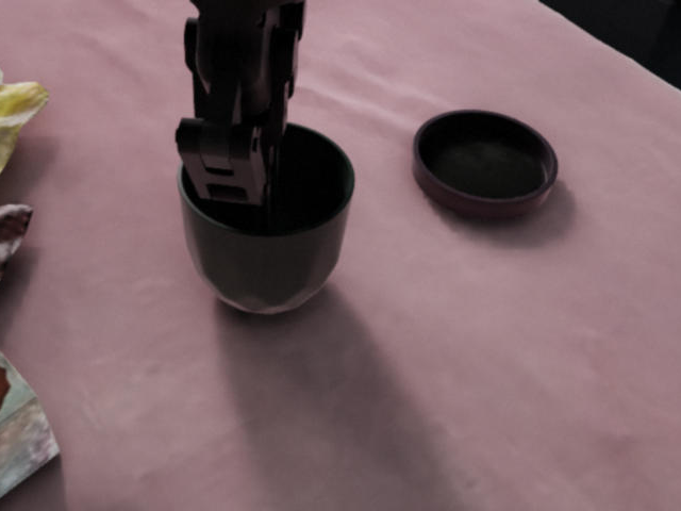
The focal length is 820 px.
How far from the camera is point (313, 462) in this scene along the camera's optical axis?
33.9cm

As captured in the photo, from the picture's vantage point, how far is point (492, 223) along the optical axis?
44.9 centimetres

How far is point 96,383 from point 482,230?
0.215m

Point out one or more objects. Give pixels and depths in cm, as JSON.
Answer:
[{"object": "dish", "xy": [449, 151], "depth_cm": 48.2}]

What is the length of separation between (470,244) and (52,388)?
0.220 m

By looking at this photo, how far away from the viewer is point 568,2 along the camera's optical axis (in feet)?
2.337

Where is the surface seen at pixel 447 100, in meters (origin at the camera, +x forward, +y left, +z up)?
(0.525, -0.069, 0.099)

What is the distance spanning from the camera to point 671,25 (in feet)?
2.172

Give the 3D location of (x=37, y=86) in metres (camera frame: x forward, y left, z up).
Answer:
(0.470, 0.174, 0.097)

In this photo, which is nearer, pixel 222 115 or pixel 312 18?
pixel 222 115

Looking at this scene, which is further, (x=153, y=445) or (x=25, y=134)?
(x=25, y=134)

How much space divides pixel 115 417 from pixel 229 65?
162 mm

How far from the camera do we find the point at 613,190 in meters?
0.476

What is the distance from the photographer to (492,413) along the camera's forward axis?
14.31 inches

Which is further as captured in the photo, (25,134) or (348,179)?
(25,134)

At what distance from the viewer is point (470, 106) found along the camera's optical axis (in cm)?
52.2

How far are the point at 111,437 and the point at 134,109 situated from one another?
22.7cm

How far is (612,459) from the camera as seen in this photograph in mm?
351
